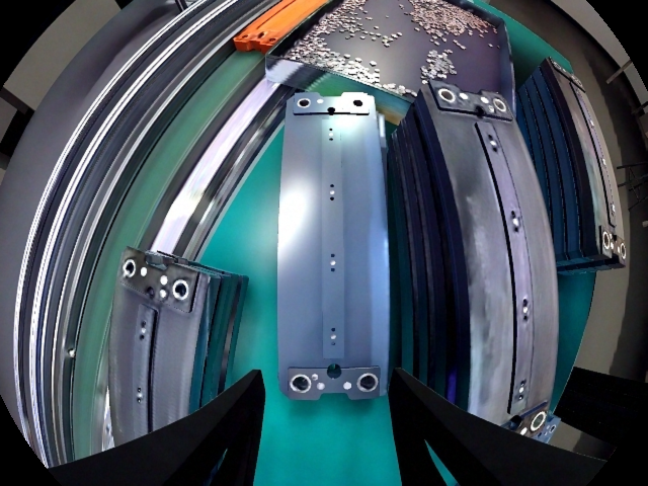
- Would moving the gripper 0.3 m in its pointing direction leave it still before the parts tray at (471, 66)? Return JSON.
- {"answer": false}
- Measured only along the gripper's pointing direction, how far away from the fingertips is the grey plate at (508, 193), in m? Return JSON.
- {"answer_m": 0.016}
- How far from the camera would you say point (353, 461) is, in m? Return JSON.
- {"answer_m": 0.116}
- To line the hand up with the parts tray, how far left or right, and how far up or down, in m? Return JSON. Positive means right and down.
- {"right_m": 0.136, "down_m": -0.187}
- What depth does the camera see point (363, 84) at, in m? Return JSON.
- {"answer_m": 0.134}
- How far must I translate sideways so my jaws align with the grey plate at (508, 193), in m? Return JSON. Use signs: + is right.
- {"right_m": 0.071}
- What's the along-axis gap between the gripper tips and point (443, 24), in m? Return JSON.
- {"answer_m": 0.160}
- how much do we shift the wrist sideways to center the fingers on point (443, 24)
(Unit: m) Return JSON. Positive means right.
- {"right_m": 0.129}
